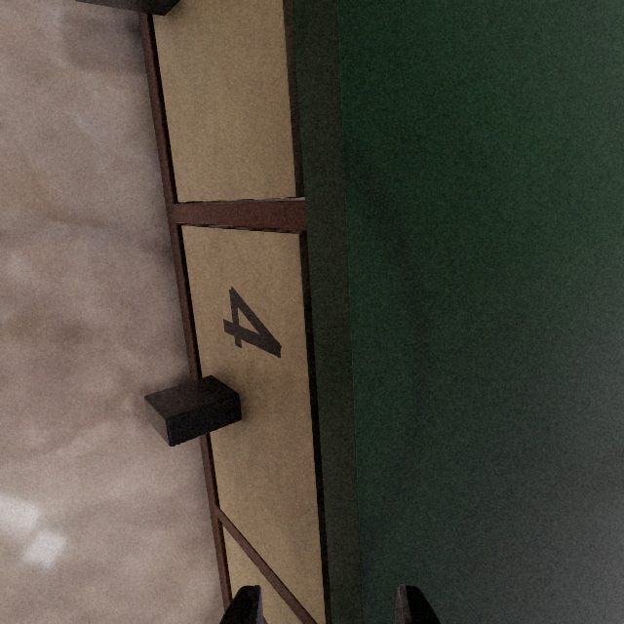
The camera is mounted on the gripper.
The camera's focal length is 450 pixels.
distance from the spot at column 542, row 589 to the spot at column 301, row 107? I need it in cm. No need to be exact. About 18 cm apart.
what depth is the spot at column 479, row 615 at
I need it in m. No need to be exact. That's 0.14 m.
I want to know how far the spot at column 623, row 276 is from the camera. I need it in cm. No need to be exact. Around 16 cm.
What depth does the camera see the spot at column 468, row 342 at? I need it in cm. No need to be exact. 11 cm or so.
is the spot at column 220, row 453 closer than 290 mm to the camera Yes.
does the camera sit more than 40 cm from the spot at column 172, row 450 No.
